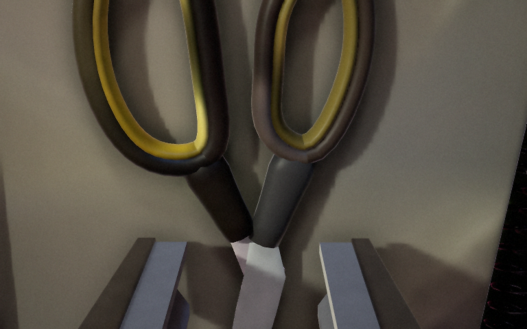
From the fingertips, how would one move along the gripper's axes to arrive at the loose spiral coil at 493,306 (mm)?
right by 70, down by 24 and forward by 31
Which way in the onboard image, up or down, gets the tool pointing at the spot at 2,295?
down
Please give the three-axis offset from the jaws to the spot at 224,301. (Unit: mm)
left by 8, down by 13 and forward by 13
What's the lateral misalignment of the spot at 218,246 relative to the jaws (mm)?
left by 9
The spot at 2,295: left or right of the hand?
left
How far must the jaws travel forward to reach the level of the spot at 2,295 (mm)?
11
